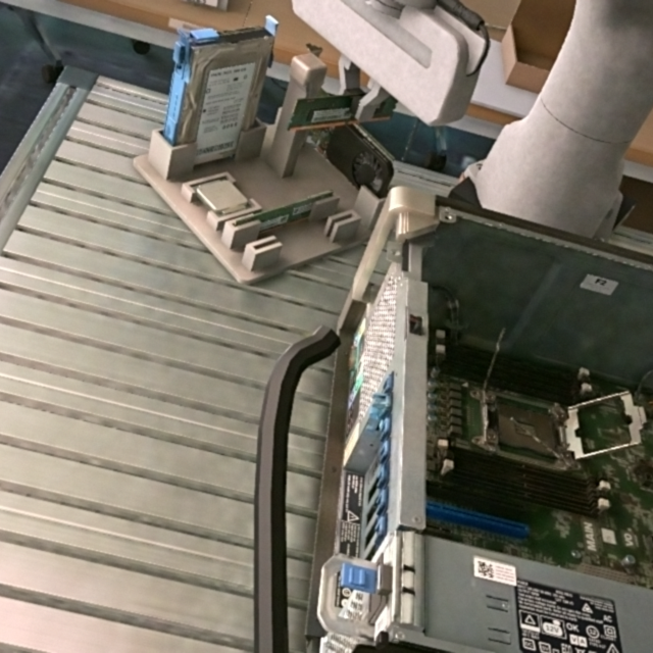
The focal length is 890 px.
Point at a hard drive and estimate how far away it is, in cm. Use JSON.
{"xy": [215, 98], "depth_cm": 92.9}
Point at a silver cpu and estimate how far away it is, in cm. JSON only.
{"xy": [212, 194], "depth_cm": 93.5}
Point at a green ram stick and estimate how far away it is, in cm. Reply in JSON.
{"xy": [292, 210], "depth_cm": 94.5}
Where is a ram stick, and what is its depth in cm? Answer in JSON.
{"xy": [313, 113], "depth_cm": 77.5}
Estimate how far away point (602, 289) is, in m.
0.807
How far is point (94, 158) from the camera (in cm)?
96.3
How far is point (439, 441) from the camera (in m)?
0.751
